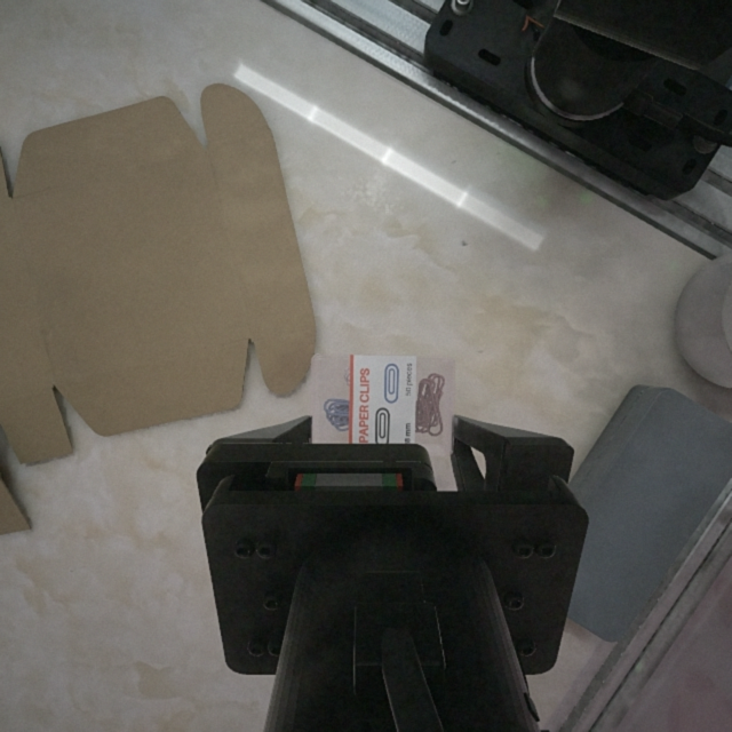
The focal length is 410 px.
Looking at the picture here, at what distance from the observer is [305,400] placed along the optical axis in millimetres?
309

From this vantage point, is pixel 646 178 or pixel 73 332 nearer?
pixel 646 178

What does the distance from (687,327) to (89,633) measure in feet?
1.613

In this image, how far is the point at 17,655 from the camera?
327mm

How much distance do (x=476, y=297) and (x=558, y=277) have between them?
59 millimetres

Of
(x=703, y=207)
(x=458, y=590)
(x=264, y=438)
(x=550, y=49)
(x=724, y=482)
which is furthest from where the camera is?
(x=703, y=207)

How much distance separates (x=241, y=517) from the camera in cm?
10.9

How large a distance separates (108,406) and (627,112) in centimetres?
41.3

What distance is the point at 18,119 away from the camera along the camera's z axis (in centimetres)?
31.4

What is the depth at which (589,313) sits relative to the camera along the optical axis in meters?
0.294

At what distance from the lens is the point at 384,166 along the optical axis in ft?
0.980

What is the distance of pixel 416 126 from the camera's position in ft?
0.972

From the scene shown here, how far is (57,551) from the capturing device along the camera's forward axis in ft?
1.060

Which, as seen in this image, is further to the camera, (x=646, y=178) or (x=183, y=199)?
(x=183, y=199)

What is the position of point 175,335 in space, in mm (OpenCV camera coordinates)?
(-140, -22, 305)

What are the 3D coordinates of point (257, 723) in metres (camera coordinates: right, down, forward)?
(-0.083, 0.274, 0.318)
